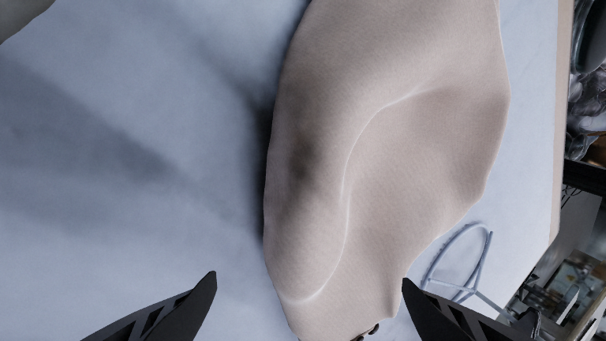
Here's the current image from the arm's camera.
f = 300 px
The wire hook stand at (463, 289) sits 34.2 centimetres from the camera.
Checking pixel (479, 128) against pixel (360, 323), the one with less depth is pixel (479, 128).
Pixel (326, 312) lies at roughly 20.8 centimetres from the camera.
Pixel (295, 221) sits 12.4 centimetres from the camera.
From the viewpoint of this photo, pixel (471, 279) is 41.4 centimetres away.
